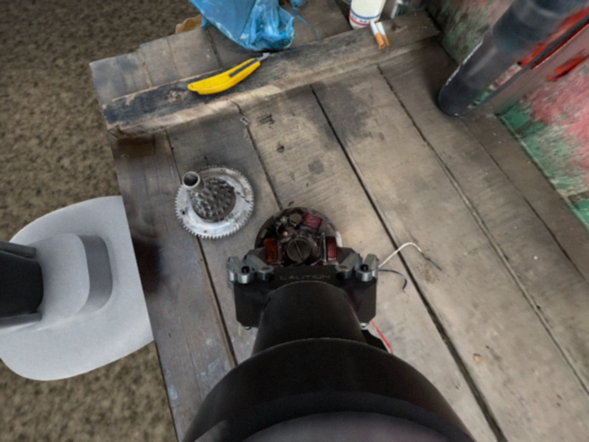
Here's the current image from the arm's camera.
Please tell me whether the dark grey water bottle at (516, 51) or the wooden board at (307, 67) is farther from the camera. the wooden board
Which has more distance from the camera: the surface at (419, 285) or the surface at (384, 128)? the surface at (384, 128)
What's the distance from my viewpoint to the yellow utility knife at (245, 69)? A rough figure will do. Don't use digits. thirty-two centimetres
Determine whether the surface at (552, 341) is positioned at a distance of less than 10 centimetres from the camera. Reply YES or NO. NO
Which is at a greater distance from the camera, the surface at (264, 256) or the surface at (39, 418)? the surface at (39, 418)
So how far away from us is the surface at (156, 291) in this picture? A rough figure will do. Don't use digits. twenty-six centimetres
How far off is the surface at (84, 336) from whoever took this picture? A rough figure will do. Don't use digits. fifty-three centimetres
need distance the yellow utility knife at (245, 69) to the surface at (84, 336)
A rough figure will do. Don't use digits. eighty-three centimetres
